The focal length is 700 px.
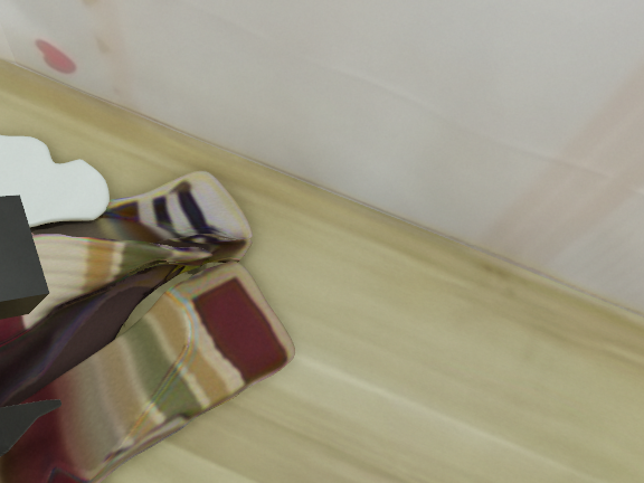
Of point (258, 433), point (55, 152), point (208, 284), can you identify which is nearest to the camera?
point (258, 433)

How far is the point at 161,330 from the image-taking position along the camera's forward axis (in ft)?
1.548

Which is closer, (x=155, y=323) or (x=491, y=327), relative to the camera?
(x=155, y=323)

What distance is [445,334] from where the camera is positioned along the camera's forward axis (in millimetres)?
500

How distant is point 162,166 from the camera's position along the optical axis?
1.742ft

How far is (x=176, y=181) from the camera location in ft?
1.702

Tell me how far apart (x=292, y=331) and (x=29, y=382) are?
17.7cm

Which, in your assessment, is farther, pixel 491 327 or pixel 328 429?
pixel 491 327

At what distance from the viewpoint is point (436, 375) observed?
0.488 m

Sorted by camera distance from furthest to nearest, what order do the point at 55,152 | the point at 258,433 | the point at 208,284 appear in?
the point at 55,152, the point at 208,284, the point at 258,433

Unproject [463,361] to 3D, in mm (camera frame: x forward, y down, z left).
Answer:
(494, 85, -99)

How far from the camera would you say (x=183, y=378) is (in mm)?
461

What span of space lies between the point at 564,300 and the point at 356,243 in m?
0.159

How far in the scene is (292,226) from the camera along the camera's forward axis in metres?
0.522

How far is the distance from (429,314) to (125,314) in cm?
21.5

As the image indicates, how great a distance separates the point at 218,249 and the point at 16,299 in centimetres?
24.9

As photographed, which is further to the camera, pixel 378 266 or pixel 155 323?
pixel 378 266

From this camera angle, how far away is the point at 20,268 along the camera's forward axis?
259 millimetres

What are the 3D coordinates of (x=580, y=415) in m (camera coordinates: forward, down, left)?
(0.487, 0.120, -0.179)

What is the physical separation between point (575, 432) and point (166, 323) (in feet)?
0.950

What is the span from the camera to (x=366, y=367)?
48.5 cm

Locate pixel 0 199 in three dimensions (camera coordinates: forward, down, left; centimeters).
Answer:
(26.5, -1.6, 12.4)

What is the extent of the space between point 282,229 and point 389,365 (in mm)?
126
